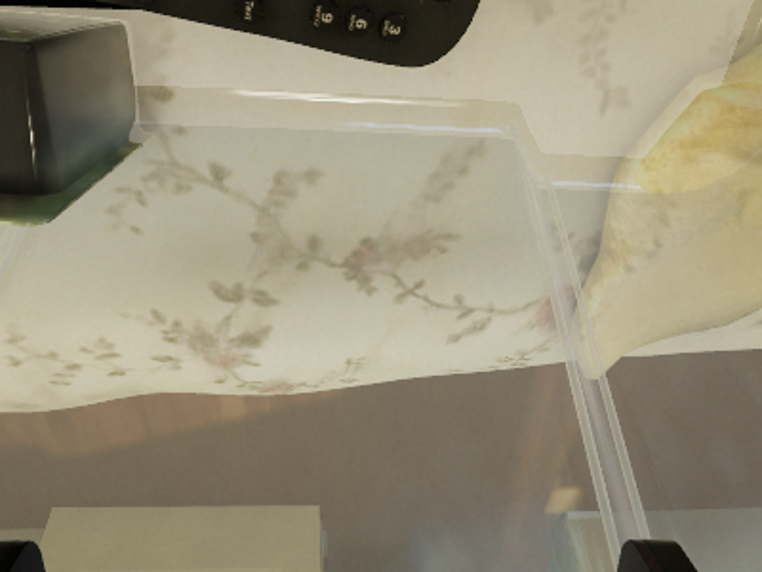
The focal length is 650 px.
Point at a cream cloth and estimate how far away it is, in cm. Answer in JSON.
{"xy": [730, 122], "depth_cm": 23.1}
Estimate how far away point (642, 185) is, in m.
0.26
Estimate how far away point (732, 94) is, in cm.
23.4
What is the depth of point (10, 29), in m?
0.18
